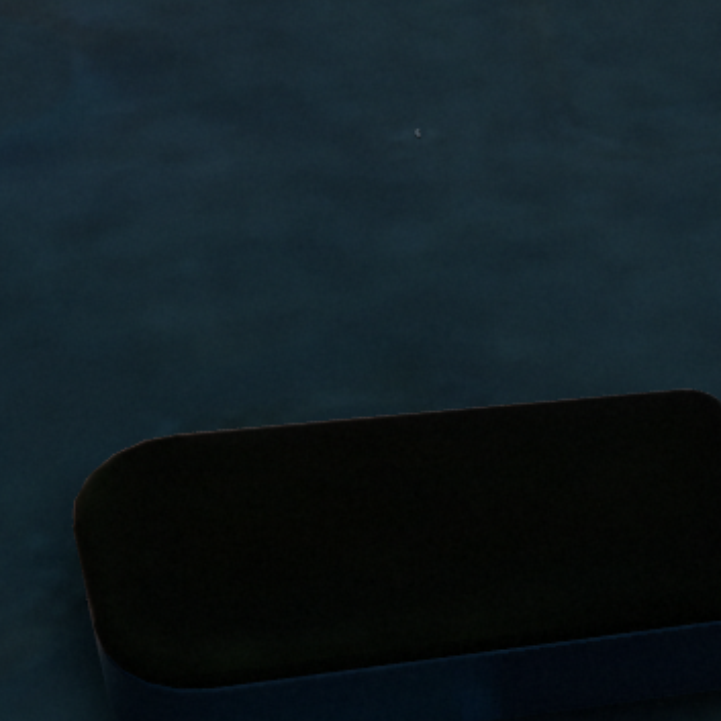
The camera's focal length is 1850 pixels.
Give me the range from the camera to the whiteboard eraser near 266,527. -> 31.0 cm
Point 425,679 vs point 186,419: is the first one farther from the camera? -> no
Along the viewing direction, how far away is point 517,389? -> 37.7 cm
depth of point 628,429 -> 32.8 cm
Between point 380,470 and point 562,352, which is further from where the shot was taken? -> point 562,352
